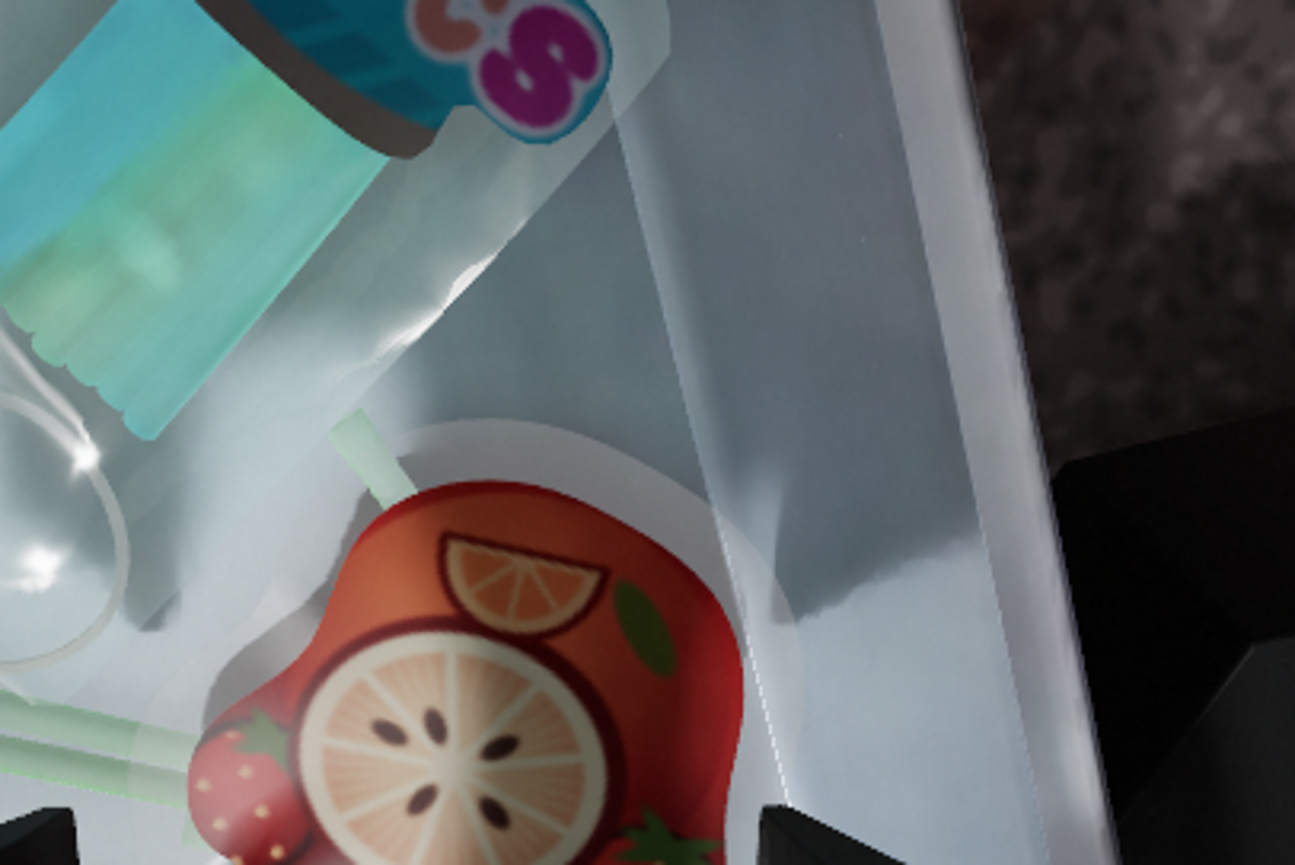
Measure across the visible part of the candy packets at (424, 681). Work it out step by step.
Real size: about 6.8 cm
Edges: (172, 677), (803, 689)
Apparent size = sqrt((803 - 172)^2 + (689 - 677)^2) = 631 px
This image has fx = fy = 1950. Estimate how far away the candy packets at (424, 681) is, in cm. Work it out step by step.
Distance from the camera = focal length * real size / apparent size = 1950 * 6.8 / 631 = 21.0 cm
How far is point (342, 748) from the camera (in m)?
0.211
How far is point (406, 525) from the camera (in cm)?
20.4
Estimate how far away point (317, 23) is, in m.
0.185
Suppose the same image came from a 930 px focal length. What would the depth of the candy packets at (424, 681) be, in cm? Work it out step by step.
Distance from the camera = focal length * real size / apparent size = 930 * 6.8 / 631 = 10.0 cm
